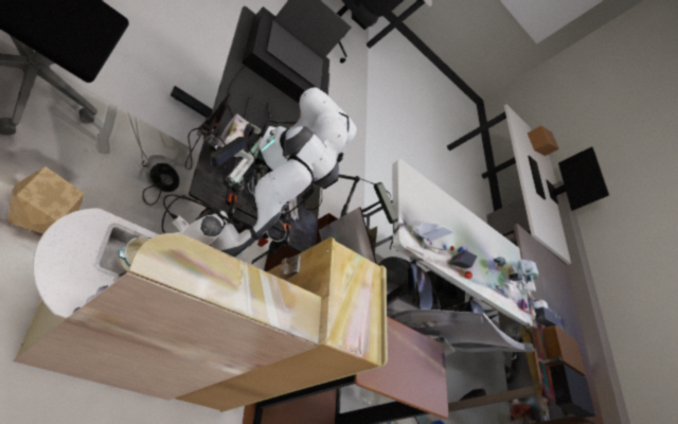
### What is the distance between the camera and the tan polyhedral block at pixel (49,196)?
~1.98 metres

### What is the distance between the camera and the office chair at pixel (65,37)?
~1.98 metres

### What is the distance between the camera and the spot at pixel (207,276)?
~1.38 metres

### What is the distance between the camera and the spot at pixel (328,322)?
~1.58 metres

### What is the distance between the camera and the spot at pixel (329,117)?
~1.70 metres

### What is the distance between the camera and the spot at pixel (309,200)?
~2.24 metres

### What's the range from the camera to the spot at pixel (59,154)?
~2.27 metres

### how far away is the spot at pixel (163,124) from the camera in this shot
~2.76 metres

